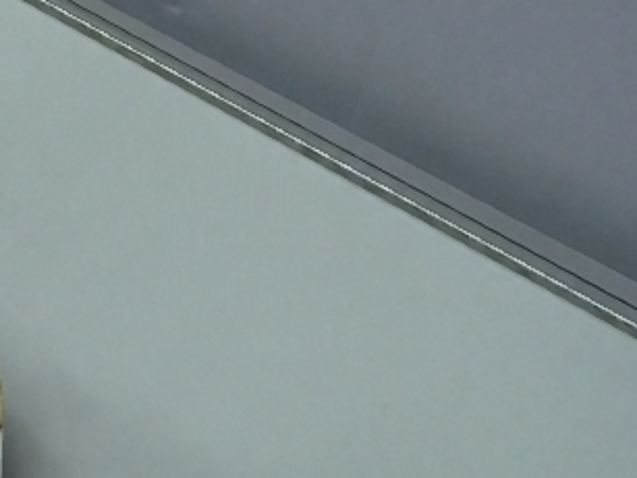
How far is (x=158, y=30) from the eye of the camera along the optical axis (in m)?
0.523

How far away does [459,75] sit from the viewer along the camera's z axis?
45.6 centimetres

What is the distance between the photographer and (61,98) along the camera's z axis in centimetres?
44.4

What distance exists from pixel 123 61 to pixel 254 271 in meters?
0.141

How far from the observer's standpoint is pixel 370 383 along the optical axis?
1.262ft

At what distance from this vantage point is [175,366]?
1.200 ft

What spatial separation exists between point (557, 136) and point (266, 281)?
0.152 meters

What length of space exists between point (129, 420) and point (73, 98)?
17.3 centimetres

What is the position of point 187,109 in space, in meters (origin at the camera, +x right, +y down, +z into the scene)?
(-0.063, -0.063, 0.461)

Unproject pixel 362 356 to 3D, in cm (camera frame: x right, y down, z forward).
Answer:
(1.7, 4.6, 39.2)

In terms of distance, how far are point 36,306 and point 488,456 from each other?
18.1 centimetres

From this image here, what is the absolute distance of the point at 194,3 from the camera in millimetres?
500

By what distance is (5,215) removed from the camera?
1.283 feet

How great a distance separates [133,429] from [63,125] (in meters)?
0.158

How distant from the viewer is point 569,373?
1.360 feet

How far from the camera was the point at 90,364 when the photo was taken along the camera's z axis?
1.169 ft

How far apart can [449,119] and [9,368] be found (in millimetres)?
242

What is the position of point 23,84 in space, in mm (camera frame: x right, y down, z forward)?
(-140, -74, 445)
